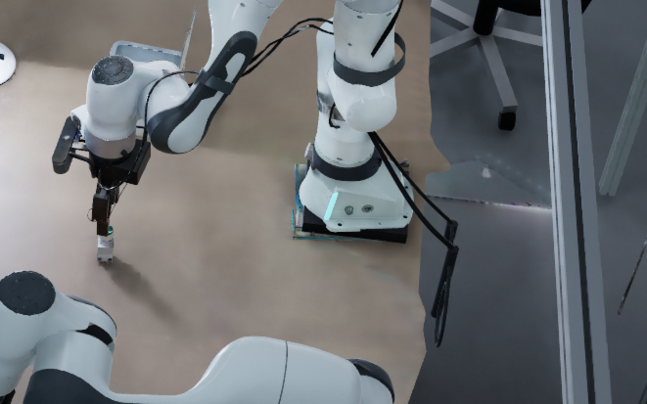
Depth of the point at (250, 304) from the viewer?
~3.46 m.

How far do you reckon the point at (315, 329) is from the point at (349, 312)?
~0.08 m.

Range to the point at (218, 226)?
~3.58 m.

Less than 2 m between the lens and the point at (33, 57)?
No.

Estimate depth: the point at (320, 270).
~3.54 m.

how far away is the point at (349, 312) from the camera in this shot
~3.47 m.

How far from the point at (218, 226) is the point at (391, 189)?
~0.34 m.

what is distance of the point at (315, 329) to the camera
~3.44 m.

